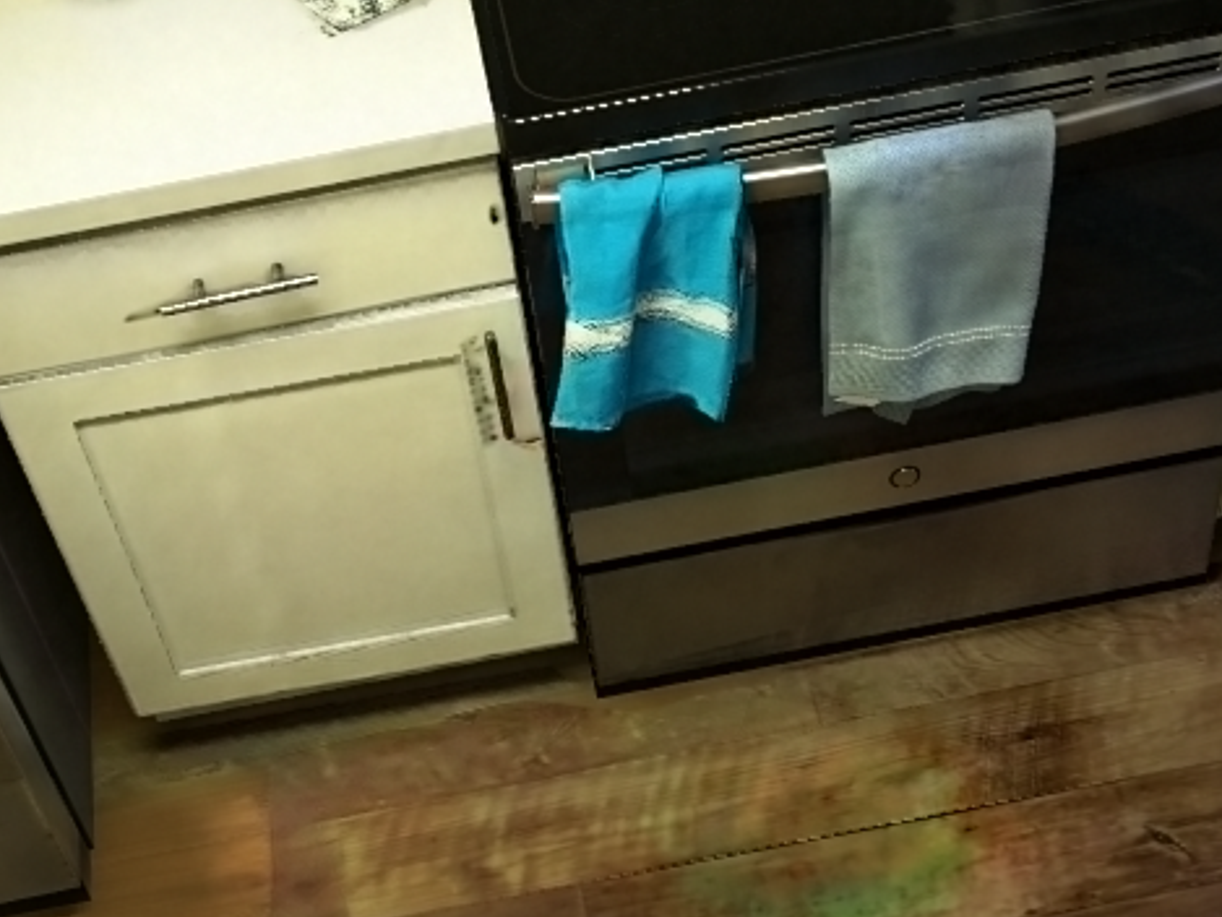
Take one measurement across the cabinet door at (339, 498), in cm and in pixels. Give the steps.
Physical size ≈ 52.9 cm
Opposite edges: (60, 547), (546, 462)
Size in the image = √((546 − 60)² + (547 − 462)²) = 493 px
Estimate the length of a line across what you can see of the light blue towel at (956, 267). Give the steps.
Physical size ≈ 21.1 cm
Opposite edges: (820, 267), (1042, 267)
Size in the image = 1042 − 820 = 222 px
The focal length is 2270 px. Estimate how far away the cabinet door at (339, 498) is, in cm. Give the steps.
Depth = focal length × physical size / size in the image = 2270 × 52.9 / 493 = 243.6 cm
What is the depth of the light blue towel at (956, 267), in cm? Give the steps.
Depth = focal length × physical size / size in the image = 2270 × 21.1 / 222 = 215.8 cm
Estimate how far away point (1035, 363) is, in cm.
240.9
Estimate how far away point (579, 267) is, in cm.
212.2
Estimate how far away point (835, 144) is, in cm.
212.8
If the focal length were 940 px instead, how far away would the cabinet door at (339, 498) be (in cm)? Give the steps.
Depth = focal length × physical size / size in the image = 940 × 52.9 / 493 = 100.9 cm
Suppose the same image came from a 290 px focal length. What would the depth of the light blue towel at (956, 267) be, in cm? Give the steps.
Depth = focal length × physical size / size in the image = 290 × 21.1 / 222 = 27.6 cm
